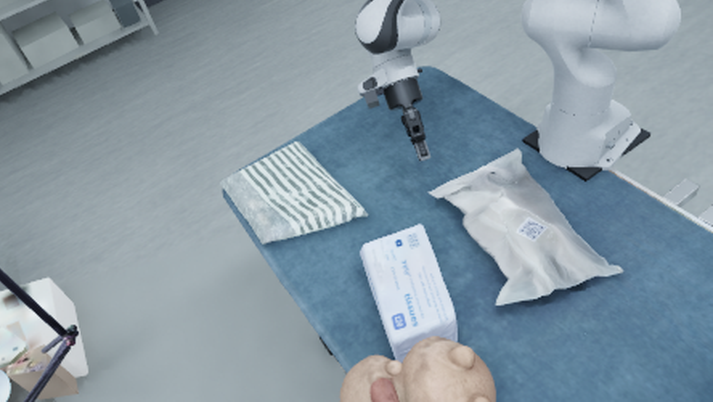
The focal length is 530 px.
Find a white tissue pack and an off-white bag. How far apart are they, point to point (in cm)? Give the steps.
White tissue pack: at (400, 254), depth ~ 98.7 cm
Off-white bag: at (508, 196), depth ~ 106.3 cm
Gap in the image plane ~ 25.3 cm
Depth gap = 106.3 - 98.7 = 7.6 cm
Straight-line distance = sqrt(gap in the image plane**2 + depth gap**2) = sqrt(25.3**2 + 7.6**2) = 26.4 cm
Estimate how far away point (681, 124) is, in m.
2.115
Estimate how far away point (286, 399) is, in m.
1.664
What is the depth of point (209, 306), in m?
1.976
